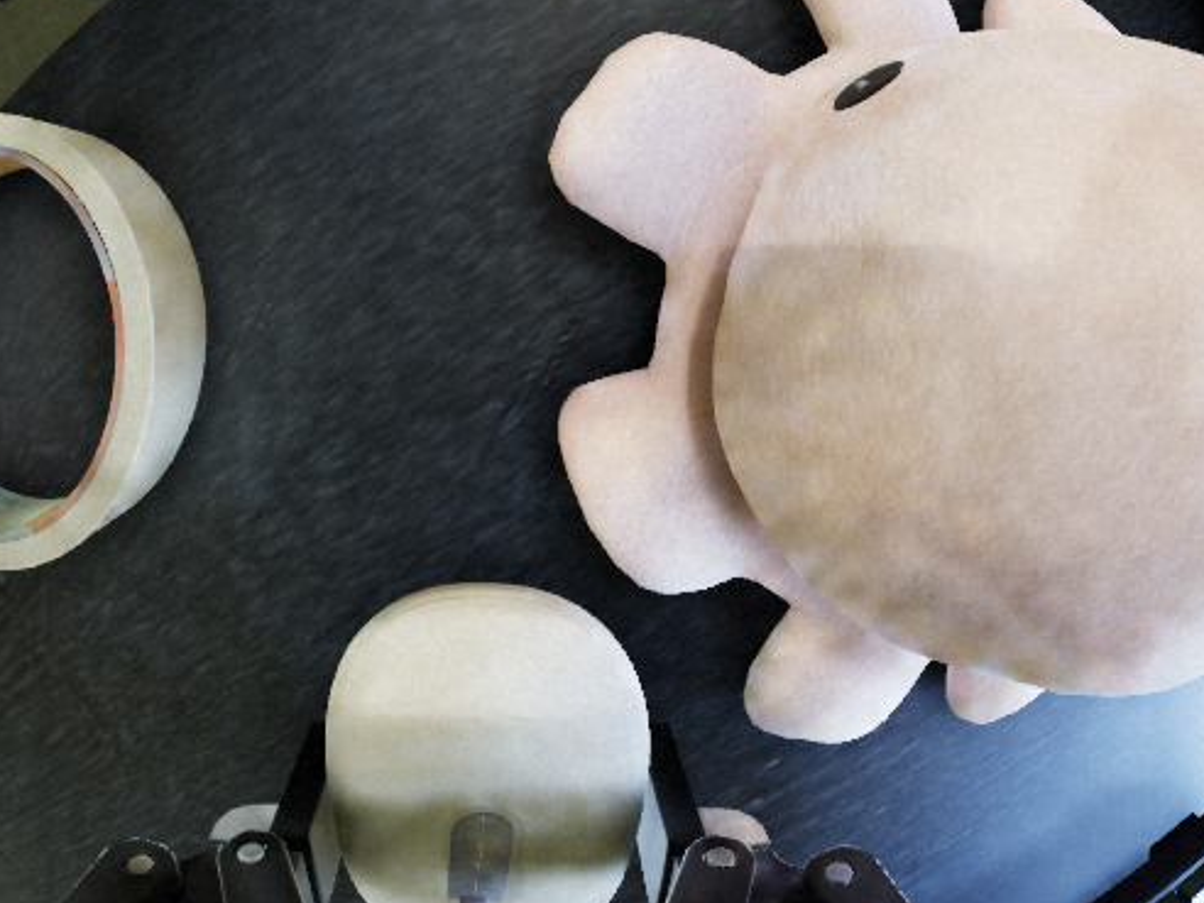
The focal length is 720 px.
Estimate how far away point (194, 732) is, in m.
0.167
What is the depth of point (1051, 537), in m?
0.061
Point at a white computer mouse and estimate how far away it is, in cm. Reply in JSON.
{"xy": [483, 828], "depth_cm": 11.6}
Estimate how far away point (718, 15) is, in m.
0.116
